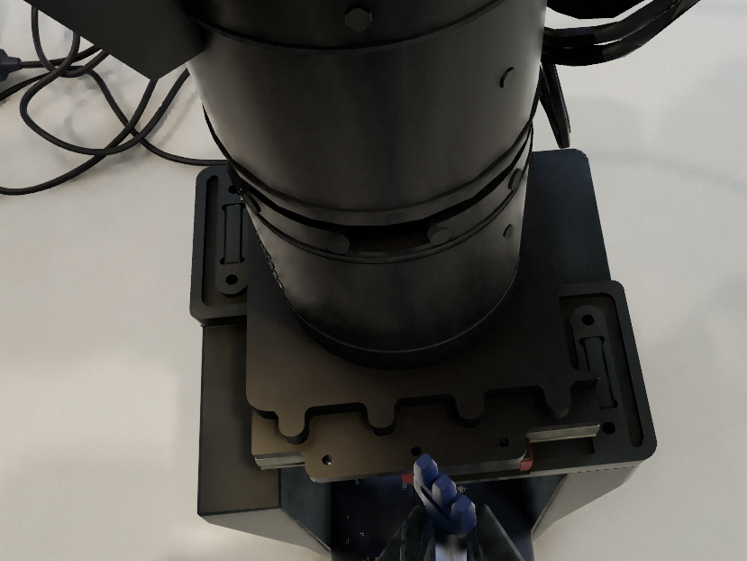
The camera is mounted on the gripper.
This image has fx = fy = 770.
The gap from the gripper tips to the black cord at (x=80, y=69) is around 0.300 m.
